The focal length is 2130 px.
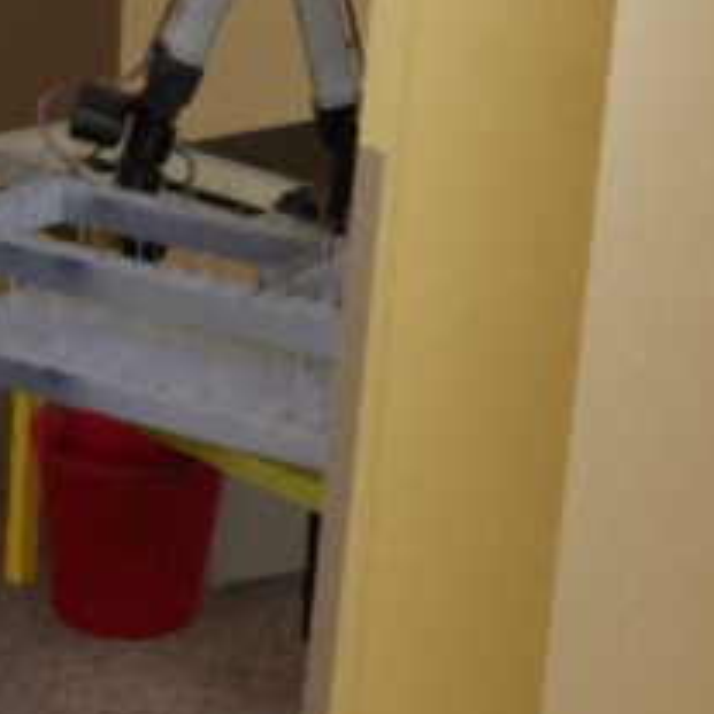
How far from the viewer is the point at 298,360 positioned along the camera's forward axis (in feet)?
7.603

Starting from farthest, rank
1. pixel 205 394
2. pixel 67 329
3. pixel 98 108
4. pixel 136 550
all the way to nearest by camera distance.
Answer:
pixel 136 550 > pixel 98 108 > pixel 67 329 > pixel 205 394

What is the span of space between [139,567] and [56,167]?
0.689m

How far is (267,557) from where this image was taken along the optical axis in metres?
3.025

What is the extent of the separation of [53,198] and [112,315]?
0.154 m

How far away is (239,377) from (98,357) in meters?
0.157

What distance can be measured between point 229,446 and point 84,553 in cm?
66.5

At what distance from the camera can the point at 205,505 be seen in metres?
2.789

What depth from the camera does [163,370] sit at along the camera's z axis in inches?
88.84

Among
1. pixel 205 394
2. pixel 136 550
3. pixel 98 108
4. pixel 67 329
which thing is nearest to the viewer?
pixel 205 394

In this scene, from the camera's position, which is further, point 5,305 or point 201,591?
point 201,591

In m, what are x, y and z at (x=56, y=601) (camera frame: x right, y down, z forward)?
(-0.398, 0.325, 2.846)

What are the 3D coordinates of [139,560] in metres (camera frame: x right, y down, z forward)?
(-0.280, 0.262, 2.763)

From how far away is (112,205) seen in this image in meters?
2.412

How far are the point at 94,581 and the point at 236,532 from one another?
0.895 feet

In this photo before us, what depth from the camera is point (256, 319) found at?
2.111 m

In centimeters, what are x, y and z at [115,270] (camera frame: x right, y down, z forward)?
(-24.6, -8.7, 217.1)

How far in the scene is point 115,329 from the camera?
2.368 m

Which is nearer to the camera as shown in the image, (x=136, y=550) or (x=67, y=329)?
(x=67, y=329)

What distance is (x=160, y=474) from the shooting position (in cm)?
270.6

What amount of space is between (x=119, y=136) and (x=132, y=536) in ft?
1.737

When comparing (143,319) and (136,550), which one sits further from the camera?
(136,550)

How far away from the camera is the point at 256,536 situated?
9.865 feet
